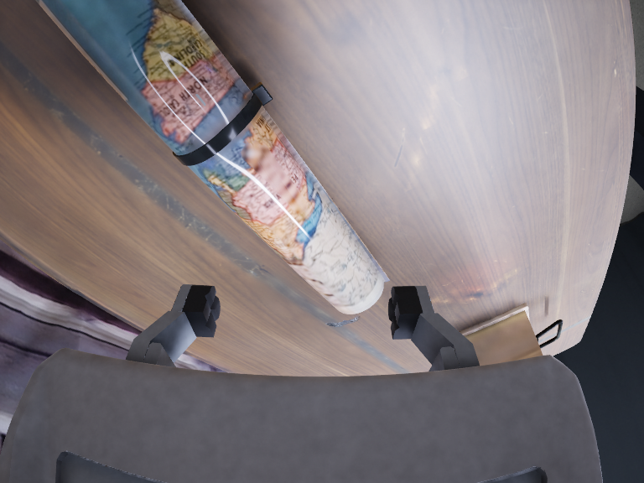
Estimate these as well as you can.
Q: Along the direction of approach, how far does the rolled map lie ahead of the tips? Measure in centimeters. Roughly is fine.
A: 9 cm.
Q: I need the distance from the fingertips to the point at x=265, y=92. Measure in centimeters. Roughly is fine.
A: 13 cm.
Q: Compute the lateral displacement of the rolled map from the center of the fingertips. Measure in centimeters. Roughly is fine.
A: 6 cm to the left.
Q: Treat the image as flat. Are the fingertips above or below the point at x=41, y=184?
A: Below.
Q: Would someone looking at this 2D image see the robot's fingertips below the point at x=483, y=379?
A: No.
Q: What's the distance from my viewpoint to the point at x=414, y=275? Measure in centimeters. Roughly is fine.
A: 38 cm.
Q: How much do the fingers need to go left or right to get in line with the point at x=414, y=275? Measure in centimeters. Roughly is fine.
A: 12 cm to the right.
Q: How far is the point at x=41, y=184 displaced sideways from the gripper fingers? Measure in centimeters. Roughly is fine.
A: 28 cm to the left.
